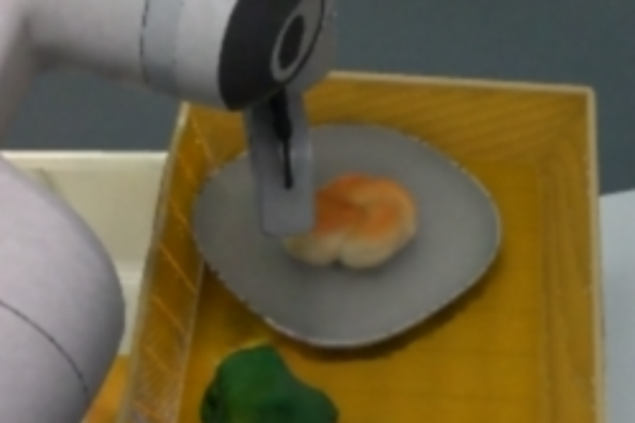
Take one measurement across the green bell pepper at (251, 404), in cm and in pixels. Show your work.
True span: about 9.3 cm
Edges: (199, 406), (331, 402)
Span in pixels = sqrt((331 - 199)^2 + (406 - 402)^2) = 132 px
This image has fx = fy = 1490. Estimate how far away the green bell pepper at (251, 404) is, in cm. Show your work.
Distance = focal length * true span / span in pixels = 1490 * 9.3 / 132 = 105.0 cm
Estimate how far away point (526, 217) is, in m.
1.20
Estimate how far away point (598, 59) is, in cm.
290.2
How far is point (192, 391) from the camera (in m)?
1.08
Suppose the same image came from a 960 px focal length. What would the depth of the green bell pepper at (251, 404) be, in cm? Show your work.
Distance = focal length * true span / span in pixels = 960 * 9.3 / 132 = 67.6 cm
